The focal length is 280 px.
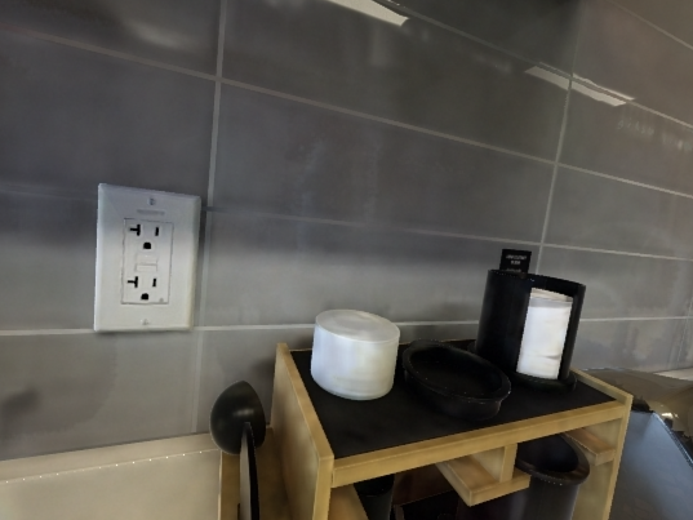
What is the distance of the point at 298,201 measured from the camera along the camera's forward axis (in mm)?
245

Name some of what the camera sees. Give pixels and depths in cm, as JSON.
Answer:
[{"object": "white round container", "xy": [338, 345], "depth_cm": 18.1}, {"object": "black utensil", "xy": [241, 408], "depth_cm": 19.2}, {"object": "black holder", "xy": [537, 320], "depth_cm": 23.1}, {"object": "black round shallow container", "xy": [454, 395], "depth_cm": 17.9}]

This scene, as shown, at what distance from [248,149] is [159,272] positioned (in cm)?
12.3

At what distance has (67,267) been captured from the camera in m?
0.19

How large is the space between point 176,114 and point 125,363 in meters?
0.20

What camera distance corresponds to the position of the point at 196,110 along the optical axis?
200mm

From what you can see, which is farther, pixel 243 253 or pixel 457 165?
pixel 457 165

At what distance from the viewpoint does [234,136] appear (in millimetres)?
214

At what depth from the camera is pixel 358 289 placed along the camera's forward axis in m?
0.29

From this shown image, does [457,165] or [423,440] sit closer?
[423,440]

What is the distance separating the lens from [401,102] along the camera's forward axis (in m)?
0.27

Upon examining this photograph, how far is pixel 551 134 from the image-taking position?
1.155 ft

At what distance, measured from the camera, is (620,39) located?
36.9 cm

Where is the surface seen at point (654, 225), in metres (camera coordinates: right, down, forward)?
(0.472, -0.059, 0.469)

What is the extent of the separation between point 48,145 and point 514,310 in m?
0.37

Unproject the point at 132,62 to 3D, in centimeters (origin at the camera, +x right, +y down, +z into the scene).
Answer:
(-15.7, -14.5, 17.9)

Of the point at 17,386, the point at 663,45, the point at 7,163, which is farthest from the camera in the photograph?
the point at 663,45

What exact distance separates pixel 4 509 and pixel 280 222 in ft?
0.93
